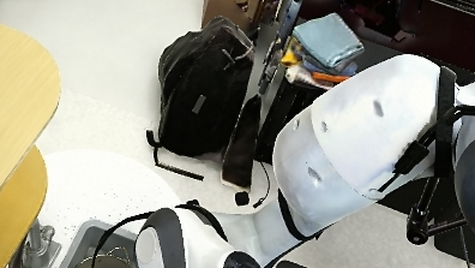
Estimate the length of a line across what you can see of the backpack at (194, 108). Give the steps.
True span ≈ 57.6 cm
Edge pixels: (177, 172), (219, 16)
Span in pixels = √((219 − 177)² + (172 − 16)²) = 162 px
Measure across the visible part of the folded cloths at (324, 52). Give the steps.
True span ≈ 23.3 cm
Edge pixels: (290, 39), (358, 66)
Span in pixels = √((358 − 290)² + (66 − 39)²) = 73 px
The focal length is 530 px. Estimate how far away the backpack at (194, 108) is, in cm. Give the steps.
Depth = focal length × true span ÷ span in pixels = 530 × 57.6 ÷ 162 = 188.4 cm
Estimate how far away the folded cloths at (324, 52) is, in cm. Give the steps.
Depth = focal length × true span ÷ span in pixels = 530 × 23.3 ÷ 73 = 169.2 cm
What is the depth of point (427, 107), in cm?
42.9
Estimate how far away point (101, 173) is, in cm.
115.0
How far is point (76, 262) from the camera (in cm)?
103.8
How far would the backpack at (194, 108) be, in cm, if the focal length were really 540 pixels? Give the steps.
Depth = focal length × true span ÷ span in pixels = 540 × 57.6 ÷ 162 = 192.0 cm
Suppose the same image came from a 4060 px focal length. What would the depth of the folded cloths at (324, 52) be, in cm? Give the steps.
Depth = focal length × true span ÷ span in pixels = 4060 × 23.3 ÷ 73 = 1295.9 cm
